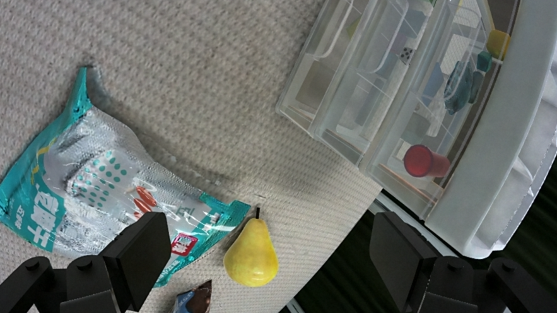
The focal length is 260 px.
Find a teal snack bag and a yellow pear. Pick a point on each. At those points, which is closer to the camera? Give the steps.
Teal snack bag: at (46, 190), depth ≈ 14.8 cm
Yellow pear: at (247, 253), depth ≈ 30.2 cm
Depths: 14.8 < 30.2
Answer: teal snack bag
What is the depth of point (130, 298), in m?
0.067
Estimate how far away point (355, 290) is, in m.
0.740
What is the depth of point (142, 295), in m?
0.073
